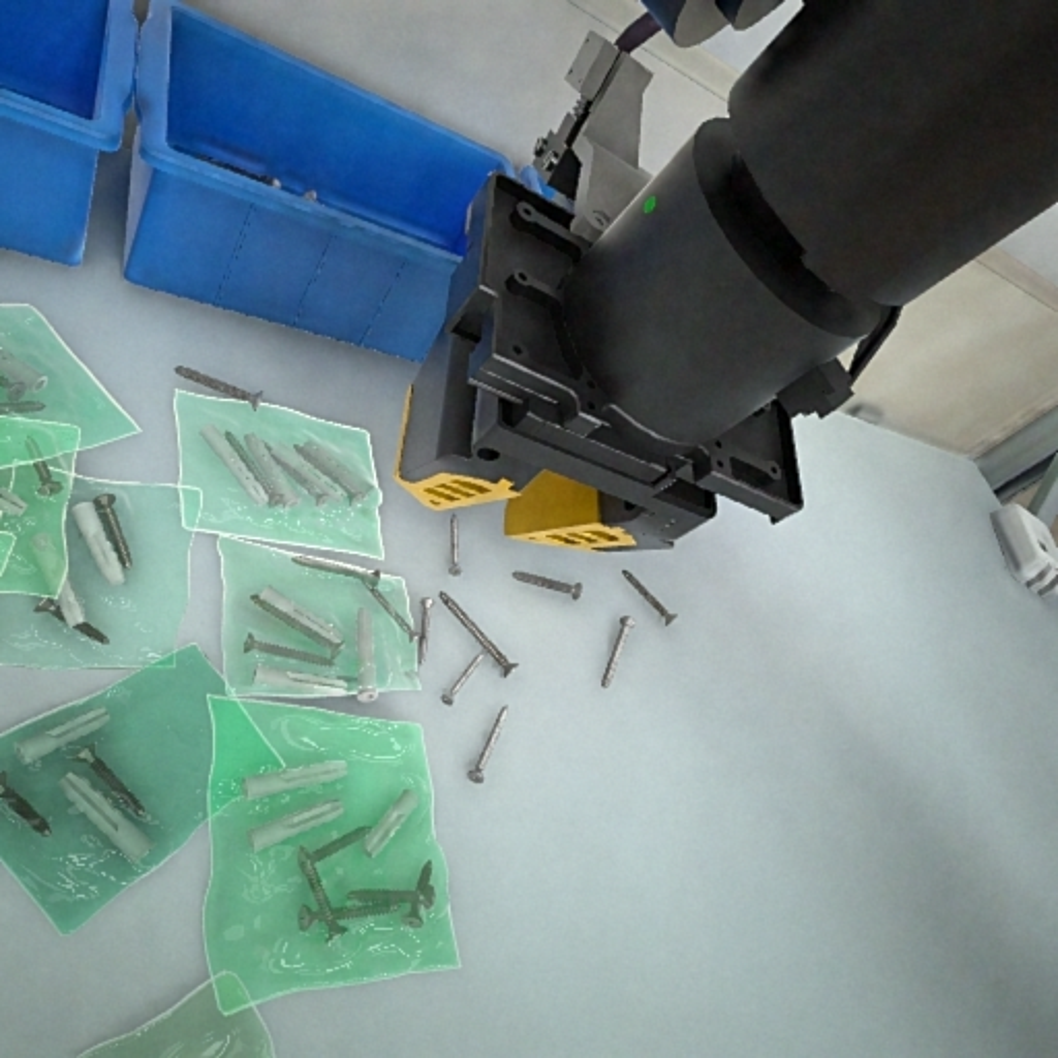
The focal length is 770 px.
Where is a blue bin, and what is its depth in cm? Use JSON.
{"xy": [341, 282], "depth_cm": 28.3}
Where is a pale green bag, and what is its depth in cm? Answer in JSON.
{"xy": [300, 623], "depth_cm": 22.0}
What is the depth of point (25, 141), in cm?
22.0
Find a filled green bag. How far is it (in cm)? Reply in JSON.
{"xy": [354, 806], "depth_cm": 19.9}
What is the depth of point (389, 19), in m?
0.299
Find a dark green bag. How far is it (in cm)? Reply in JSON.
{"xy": [131, 811], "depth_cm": 17.5}
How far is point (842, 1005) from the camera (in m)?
0.262
